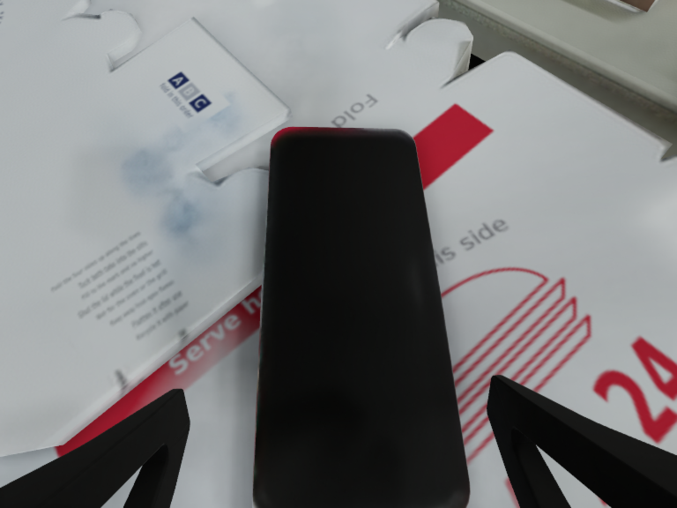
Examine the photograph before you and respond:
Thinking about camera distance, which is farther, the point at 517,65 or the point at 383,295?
the point at 517,65

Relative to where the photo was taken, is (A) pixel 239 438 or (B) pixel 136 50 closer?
(A) pixel 239 438

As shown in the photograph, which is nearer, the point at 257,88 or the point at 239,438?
the point at 239,438

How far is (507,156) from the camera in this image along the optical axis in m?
0.19

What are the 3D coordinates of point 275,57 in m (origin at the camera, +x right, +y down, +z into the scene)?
(-0.039, -0.122, 0.237)

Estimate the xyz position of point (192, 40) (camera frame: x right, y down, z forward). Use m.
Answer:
(-0.093, -0.137, 0.244)

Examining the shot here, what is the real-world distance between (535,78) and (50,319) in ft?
0.90

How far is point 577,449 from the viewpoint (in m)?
0.07

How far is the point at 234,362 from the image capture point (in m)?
0.17

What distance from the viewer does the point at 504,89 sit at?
208mm

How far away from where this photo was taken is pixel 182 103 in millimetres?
223

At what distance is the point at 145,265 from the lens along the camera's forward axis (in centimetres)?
18.3

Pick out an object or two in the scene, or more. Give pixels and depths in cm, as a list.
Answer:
- black rectangular block (343,190): 18.1 cm

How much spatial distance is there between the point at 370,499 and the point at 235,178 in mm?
155

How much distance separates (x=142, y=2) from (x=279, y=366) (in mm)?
282

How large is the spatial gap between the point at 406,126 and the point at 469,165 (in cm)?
4.0

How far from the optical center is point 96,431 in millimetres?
161

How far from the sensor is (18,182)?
212 millimetres
